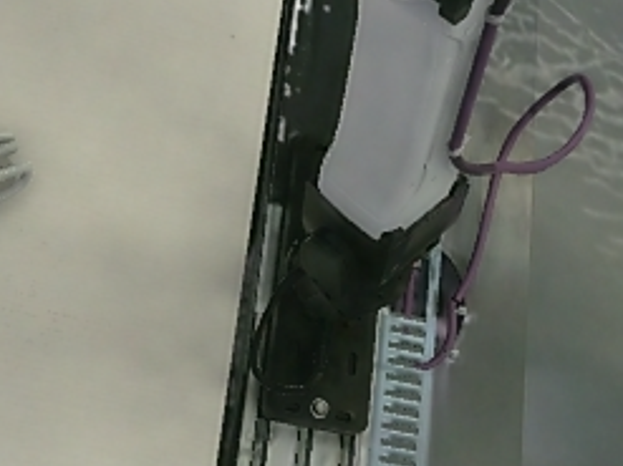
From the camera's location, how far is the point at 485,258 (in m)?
0.844

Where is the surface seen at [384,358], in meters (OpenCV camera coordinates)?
(0.047, 0.085, 0.798)

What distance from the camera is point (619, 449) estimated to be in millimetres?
843

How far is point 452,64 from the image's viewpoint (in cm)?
52.4

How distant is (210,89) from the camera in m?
0.802

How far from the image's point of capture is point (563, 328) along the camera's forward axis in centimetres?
85.1

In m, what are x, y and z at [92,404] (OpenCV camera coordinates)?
(-0.142, 0.110, 0.722)

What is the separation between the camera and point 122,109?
0.775 meters

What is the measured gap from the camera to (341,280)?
26.08 inches

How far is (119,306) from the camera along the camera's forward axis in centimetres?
74.3

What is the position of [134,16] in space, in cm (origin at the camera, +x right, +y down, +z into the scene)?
(-12.7, -15.6, 79.4)

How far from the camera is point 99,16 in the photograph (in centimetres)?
78.5
